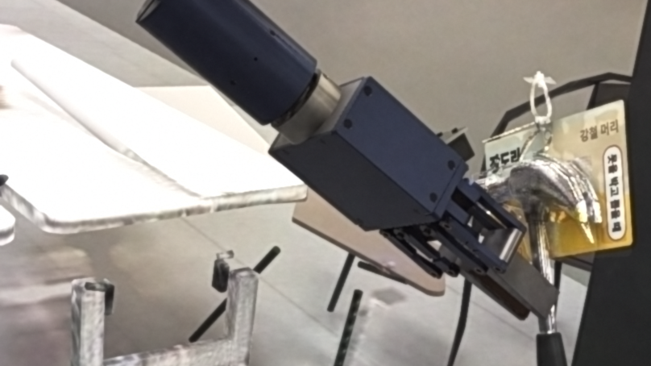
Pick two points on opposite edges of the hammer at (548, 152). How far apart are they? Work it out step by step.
Actual span: about 12.1 cm
Opposite edges: (544, 77), (555, 260)
Span in the image = sqrt((555 - 544)^2 + (260 - 77)^2) = 183 px
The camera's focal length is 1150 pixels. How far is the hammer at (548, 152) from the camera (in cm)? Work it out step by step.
Depth = focal length * actual span / span in the image = 1150 * 12.1 / 183 = 76.0 cm
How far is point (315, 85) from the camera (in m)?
0.631
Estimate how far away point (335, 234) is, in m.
2.640
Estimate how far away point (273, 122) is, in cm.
64.8
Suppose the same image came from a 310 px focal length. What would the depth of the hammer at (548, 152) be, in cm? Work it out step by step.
Depth = focal length * actual span / span in the image = 310 * 12.1 / 183 = 20.5 cm
